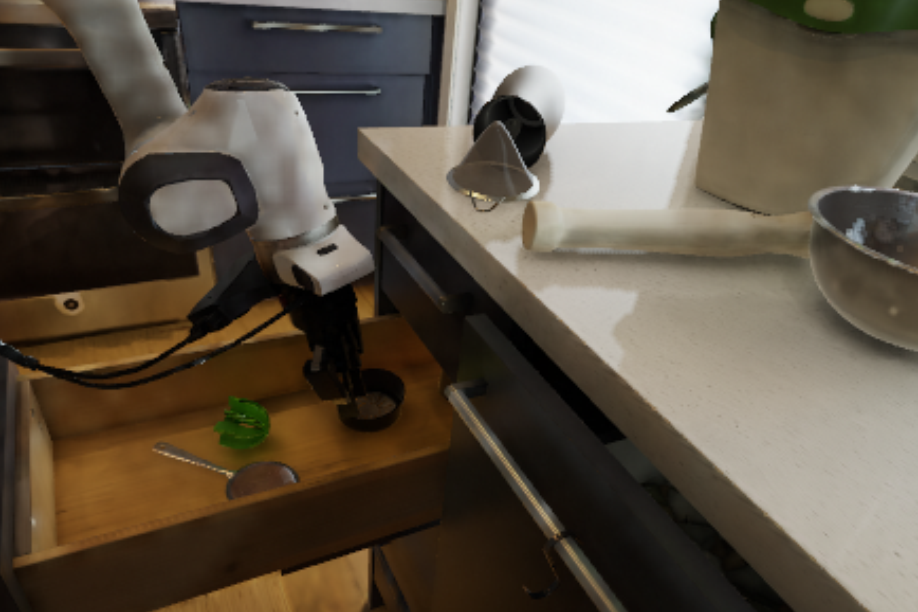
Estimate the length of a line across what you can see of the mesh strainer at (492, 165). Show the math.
Actual span ≈ 7.7 cm
Edges: (446, 180), (519, 157)
Span in the image = √((519 - 446)² + (180 - 157)²) = 77 px
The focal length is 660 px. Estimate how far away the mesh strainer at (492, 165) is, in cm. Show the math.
Depth = focal length × actual span / span in the image = 660 × 7.7 / 77 = 66.0 cm
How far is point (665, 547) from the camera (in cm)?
36.9
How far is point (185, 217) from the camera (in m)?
0.56
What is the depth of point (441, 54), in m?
1.90
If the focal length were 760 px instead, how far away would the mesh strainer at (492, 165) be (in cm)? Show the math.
Depth = focal length × actual span / span in the image = 760 × 7.7 / 77 = 76.0 cm
